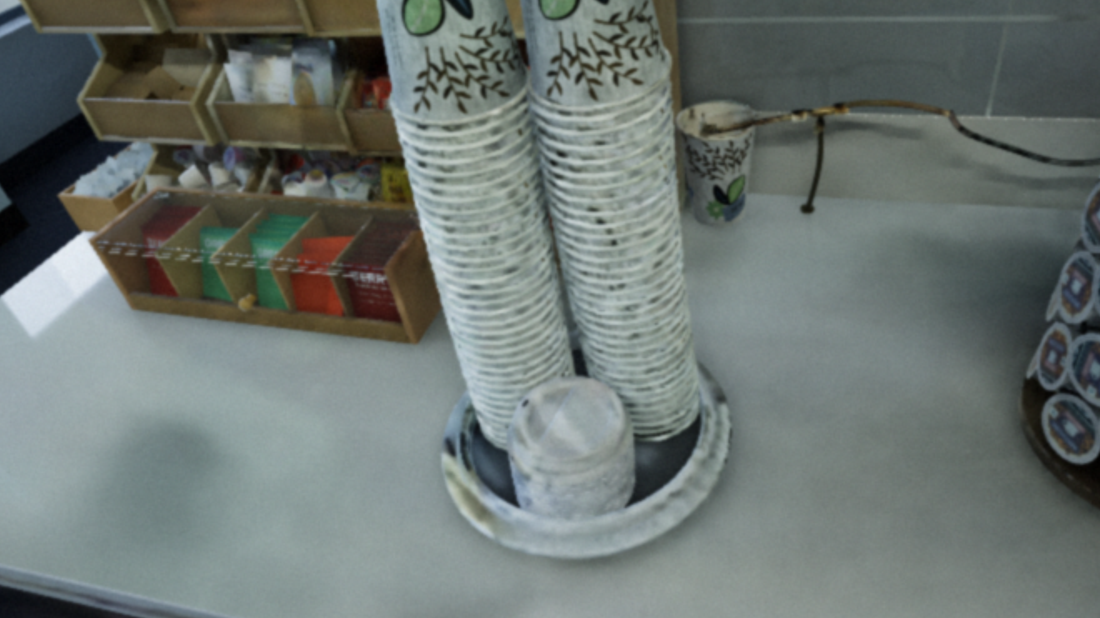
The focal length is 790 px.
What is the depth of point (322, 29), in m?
0.753
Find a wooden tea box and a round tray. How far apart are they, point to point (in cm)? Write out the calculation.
Wooden tea box: at (249, 280), depth ≈ 79.8 cm
Round tray: at (659, 473), depth ≈ 62.4 cm
Gap in the image plane ≈ 43.1 cm
Depth gap = 79.8 - 62.4 = 17.4 cm
Straight-line distance = sqrt(gap in the image plane^2 + depth gap^2) = sqrt(43.1^2 + 17.4^2) = 46.5 cm
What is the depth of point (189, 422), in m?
0.741
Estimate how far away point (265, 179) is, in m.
0.949
